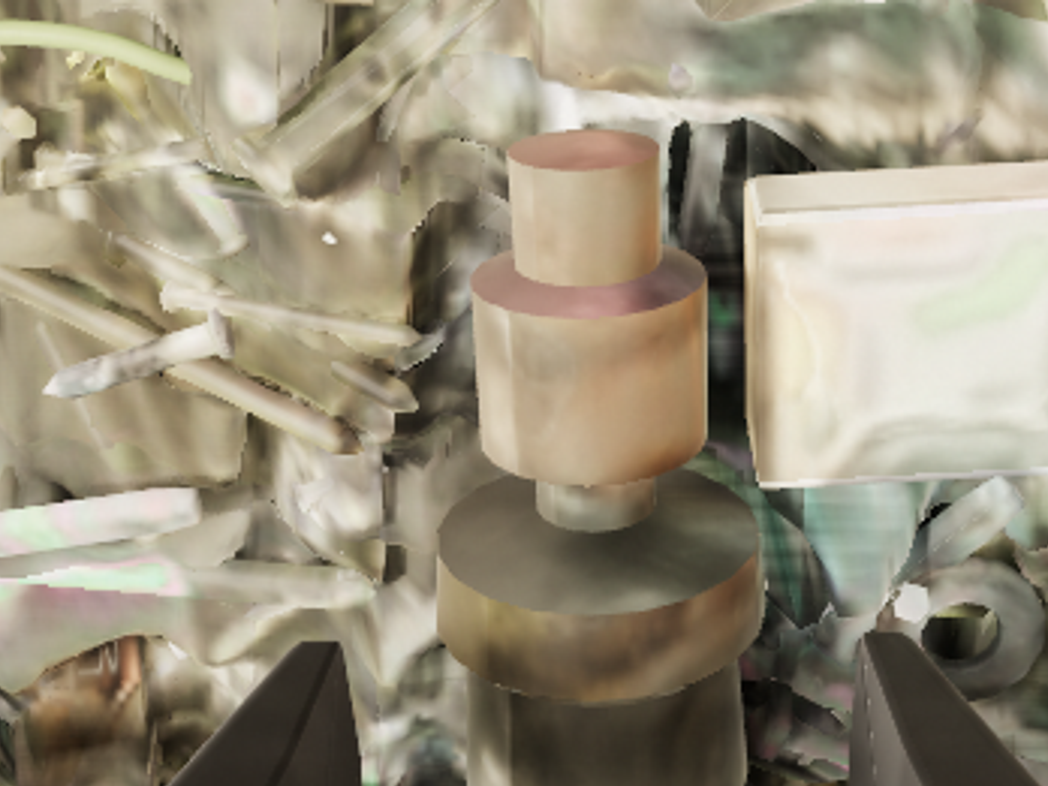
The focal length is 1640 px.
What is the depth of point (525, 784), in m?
0.110
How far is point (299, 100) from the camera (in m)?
0.117
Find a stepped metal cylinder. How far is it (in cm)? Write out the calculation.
Position in the image: (612, 691)
Opposite edges: (464, 498), (740, 498)
Span in pixels = 740 - 464 = 276 px
Real span ≈ 1.9 cm
Depth = focal length · real span / span in pixels = 1640 · 1.9 / 276 = 11.3 cm
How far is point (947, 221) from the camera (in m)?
0.100
